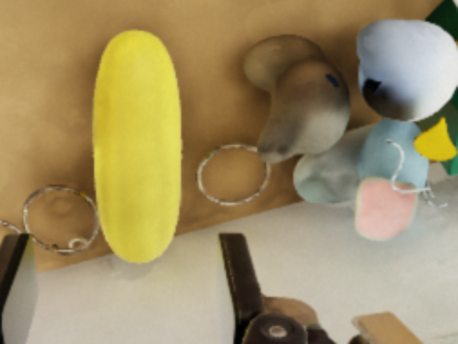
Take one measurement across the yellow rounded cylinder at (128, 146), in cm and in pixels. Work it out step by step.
Real size ~ 3.0 cm
Edges: (94, 146), (181, 146)
Apparent size = 181 - 94 = 87 px
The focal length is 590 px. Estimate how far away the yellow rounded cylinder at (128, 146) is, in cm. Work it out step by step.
Depth = focal length * real size / apparent size = 590 * 3.0 / 87 = 20.3 cm
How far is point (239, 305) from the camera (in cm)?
12.8
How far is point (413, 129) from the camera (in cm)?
19.3
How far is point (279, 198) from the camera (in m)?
0.252
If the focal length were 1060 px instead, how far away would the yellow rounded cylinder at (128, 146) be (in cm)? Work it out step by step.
Depth = focal length * real size / apparent size = 1060 * 3.0 / 87 = 36.6 cm
